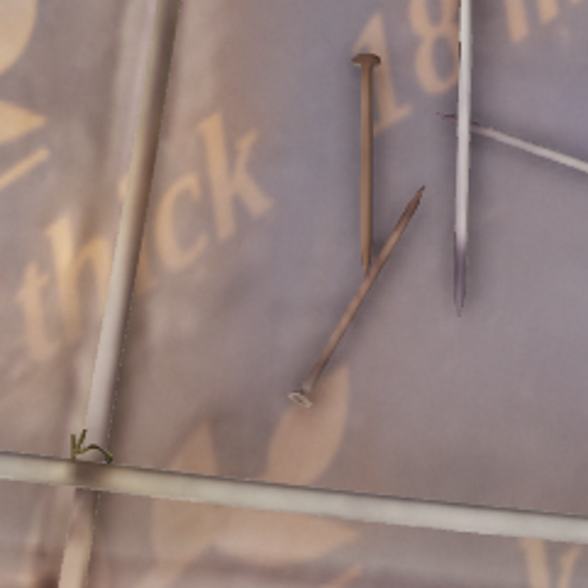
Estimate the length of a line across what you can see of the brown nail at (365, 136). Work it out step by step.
Actual size ≈ 7.4 cm
Edges: (365, 53), (365, 272)
Size in the image = 272 - 53 = 219 px
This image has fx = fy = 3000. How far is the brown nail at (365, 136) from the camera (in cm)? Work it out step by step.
Depth = focal length × actual size / size in the image = 3000 × 7.4 / 219 = 101.4 cm
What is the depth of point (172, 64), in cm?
100.1
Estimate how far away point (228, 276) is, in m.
0.981
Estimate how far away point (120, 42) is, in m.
1.003
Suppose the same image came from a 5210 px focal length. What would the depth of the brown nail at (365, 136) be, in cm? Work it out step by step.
Depth = focal length × actual size / size in the image = 5210 × 7.4 / 219 = 176.0 cm
